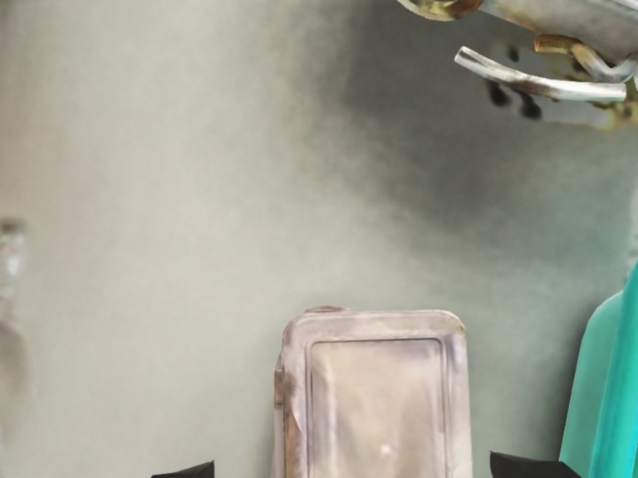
Pixel (615,6) appears at a camera distance of 19.8 centimetres.
A string stretched from pixel (614,87) to pixel (494,8) would measure 4.7 centimetres.
Measured from the camera, pixel (297,455) is 23.2 centimetres away.
The camera sees pixel (381,356) at a depth of 23.8 centimetres.
As the crow flies, pixel (297,455) to pixel (615,6) is 17.8 centimetres.
From where the picture was taken, pixel (494,8) is about 22.4 centimetres away.
From the look of it, pixel (283,337) is 23.7 centimetres from the camera.
